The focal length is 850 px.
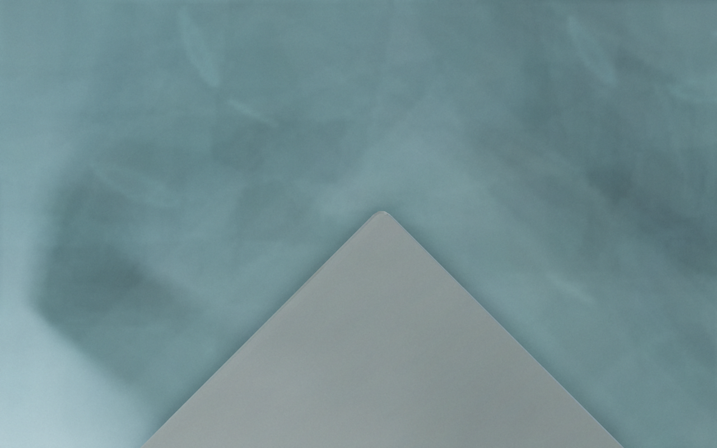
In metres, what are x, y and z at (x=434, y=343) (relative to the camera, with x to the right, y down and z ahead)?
(0.007, 0.011, 0.076)

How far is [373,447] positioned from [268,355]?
0.012 m

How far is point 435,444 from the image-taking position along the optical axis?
0.250 ft

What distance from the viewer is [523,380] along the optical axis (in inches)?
3.01

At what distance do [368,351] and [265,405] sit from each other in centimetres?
1.0

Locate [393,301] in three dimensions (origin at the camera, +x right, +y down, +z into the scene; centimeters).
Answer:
(0.3, 0.7, 7.6)

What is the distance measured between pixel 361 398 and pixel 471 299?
1.3 centimetres

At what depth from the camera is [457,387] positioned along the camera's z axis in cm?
7.6

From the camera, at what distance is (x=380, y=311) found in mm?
76

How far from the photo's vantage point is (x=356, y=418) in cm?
7.6

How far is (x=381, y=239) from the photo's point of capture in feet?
0.251

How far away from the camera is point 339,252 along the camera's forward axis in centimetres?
7.7

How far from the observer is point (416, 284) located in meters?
0.076

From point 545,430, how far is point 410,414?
12mm

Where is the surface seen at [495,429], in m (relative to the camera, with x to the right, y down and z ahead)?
(0.012, 0.018, 0.076)

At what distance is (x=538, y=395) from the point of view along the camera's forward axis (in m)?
0.076
